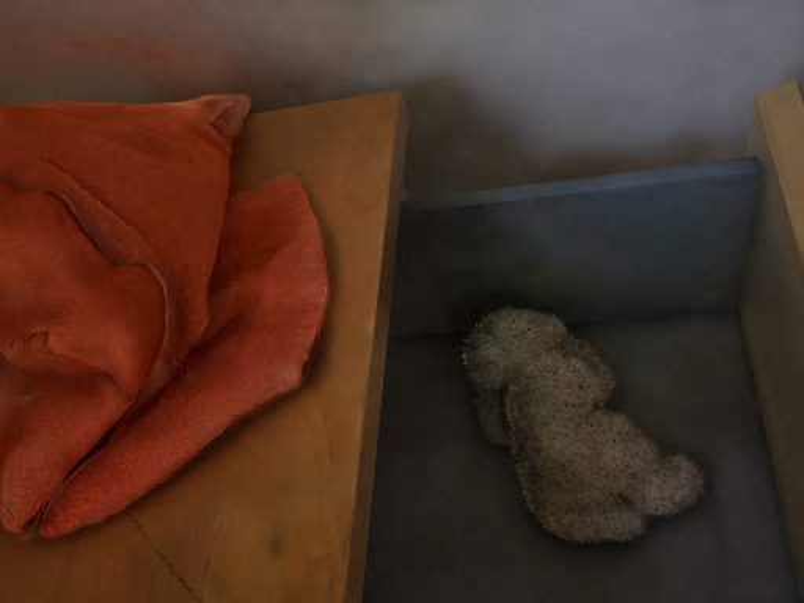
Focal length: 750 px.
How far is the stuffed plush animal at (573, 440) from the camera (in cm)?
52.3
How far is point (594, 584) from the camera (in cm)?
50.2
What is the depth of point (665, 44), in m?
0.518
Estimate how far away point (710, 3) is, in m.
0.490
